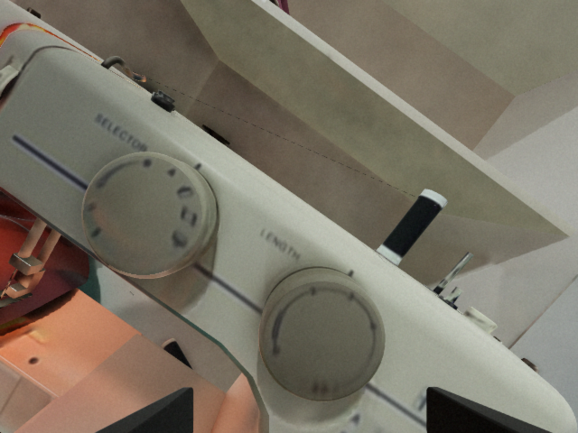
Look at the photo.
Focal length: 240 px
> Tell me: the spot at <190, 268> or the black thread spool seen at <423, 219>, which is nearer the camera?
The spot at <190, 268>.
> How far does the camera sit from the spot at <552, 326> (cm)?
Approximately 31.6 centimetres.
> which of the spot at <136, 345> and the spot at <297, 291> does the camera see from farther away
The spot at <136, 345>.
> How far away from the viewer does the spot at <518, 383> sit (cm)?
Approximately 9.5 centimetres.
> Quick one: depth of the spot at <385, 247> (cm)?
Approximately 17.5 centimetres.
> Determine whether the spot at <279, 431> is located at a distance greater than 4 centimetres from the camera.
Yes.
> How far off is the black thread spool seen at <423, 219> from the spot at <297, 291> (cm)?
Approximately 12.8 centimetres.
